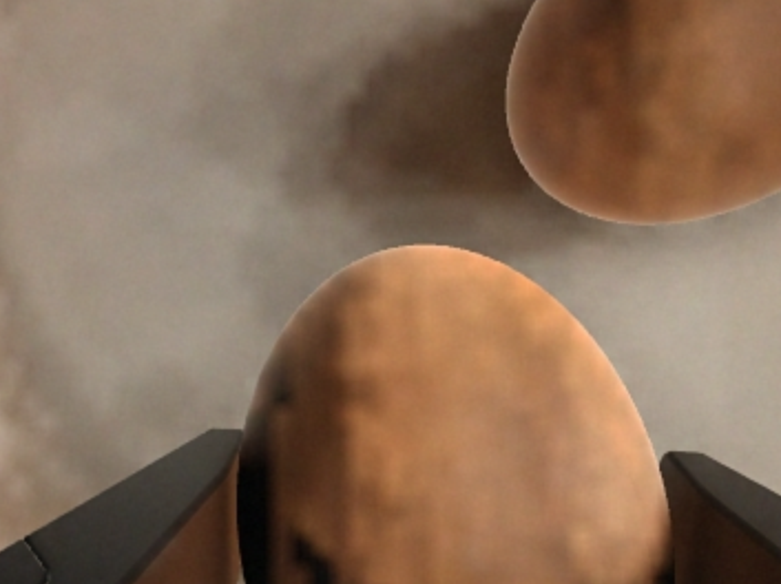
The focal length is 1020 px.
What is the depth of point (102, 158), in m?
0.16
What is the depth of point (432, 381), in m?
0.09
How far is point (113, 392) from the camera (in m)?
0.17
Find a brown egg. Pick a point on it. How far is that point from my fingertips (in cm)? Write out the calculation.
Where the fingertips would meet: at (440, 484), depth: about 11.3 cm
Brown egg: at (419, 571), depth: about 8.4 cm
Ahead = object depth - fingertip depth = 8.4 - 11.3 = -2.9 cm
Right of the fingertips: about -0.3 cm
Down from the fingertips: about 0.4 cm
Distance = sqrt(ahead^2 + right^2 + down^2) = sqrt((-2.9)^2 + (-0.3)^2 + 0.4^2) = 2.9 cm
